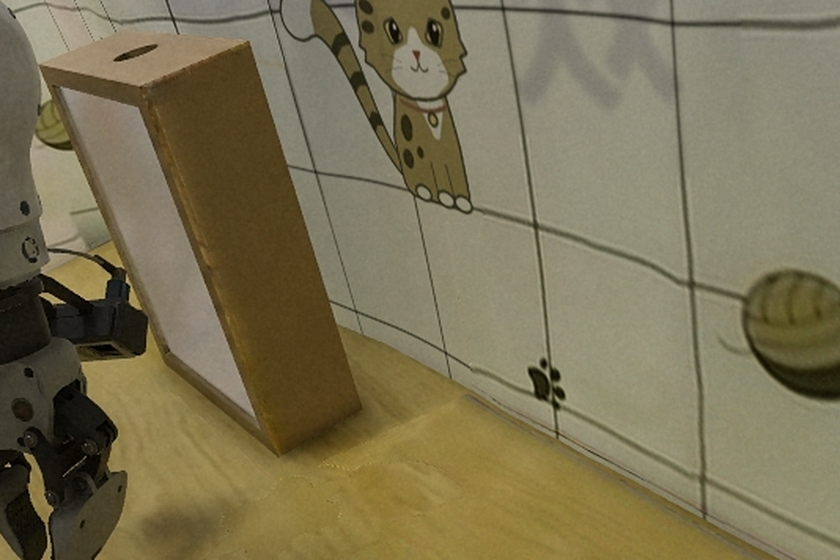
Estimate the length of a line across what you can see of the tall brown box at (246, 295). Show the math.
Actual size ~ 31.1 cm
Edges: (134, 31), (308, 440)
Size in the image = sqrt((308 - 134)**2 + (440 - 31)**2) = 444 px
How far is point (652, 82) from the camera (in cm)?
42.6
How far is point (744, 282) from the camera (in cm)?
43.1
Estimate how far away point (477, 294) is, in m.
0.64
